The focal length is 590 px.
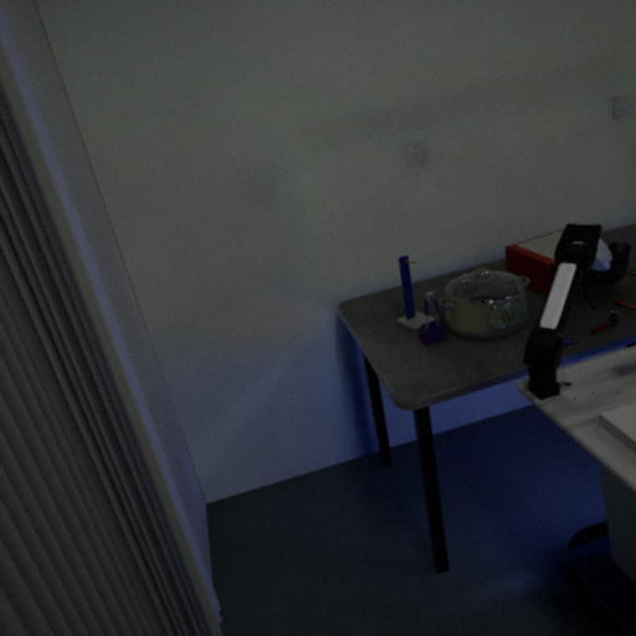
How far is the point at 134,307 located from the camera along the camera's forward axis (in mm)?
2029

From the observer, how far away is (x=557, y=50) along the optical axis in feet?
6.91

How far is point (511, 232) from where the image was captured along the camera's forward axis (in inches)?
92.17

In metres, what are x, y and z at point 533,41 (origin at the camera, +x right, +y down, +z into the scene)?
(0.762, -0.977, 2.074)

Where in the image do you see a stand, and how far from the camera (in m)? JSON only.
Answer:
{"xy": [410, 321], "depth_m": 1.991}

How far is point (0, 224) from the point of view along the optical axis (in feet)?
2.96

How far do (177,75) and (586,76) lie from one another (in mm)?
1478

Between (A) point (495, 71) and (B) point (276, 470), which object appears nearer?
(A) point (495, 71)

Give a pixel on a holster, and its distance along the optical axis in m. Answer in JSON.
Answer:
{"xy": [426, 337], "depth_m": 1.843}

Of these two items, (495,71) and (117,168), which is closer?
(117,168)

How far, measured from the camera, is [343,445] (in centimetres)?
254.5

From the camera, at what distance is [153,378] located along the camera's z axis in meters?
2.02

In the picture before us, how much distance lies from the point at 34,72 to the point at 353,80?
1.00 meters

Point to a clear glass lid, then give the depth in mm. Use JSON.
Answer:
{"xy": [483, 291], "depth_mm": 1765}

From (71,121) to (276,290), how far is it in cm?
87.9

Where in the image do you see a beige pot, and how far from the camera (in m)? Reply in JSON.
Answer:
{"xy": [471, 324], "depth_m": 1.783}

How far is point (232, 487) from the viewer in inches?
98.25

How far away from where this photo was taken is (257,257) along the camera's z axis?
2141mm

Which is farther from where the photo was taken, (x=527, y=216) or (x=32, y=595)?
(x=527, y=216)

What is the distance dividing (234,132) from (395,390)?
1012mm

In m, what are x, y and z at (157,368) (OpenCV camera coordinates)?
(-0.593, 0.185, 2.163)
